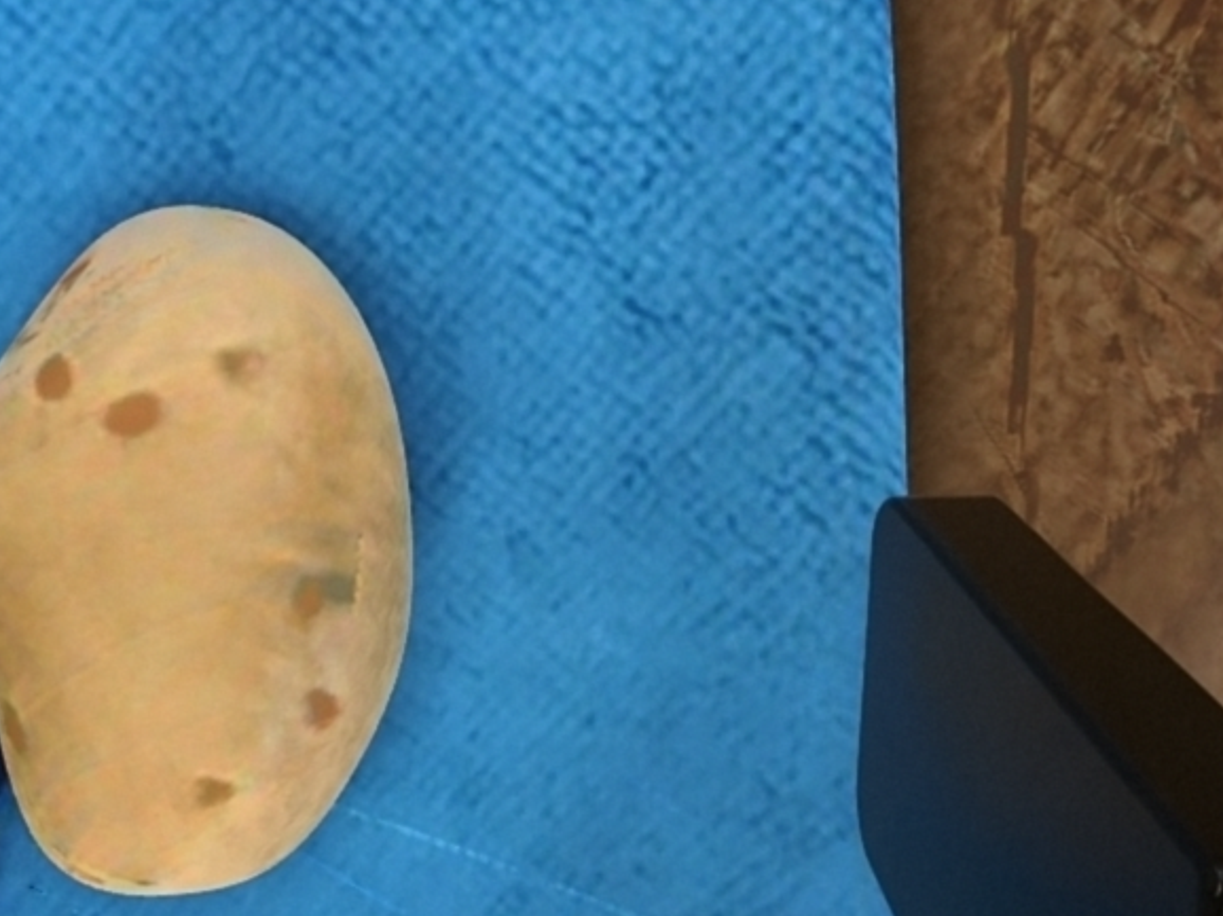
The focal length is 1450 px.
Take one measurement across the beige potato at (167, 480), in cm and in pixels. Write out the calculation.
Real size: about 5.4 cm
Opposite edges: (92, 245), (287, 856)
Size in the image = sqrt((287 - 92)^2 + (856 - 245)^2) = 641 px
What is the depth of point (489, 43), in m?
0.134
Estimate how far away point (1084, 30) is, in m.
0.143
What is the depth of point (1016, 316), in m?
0.150
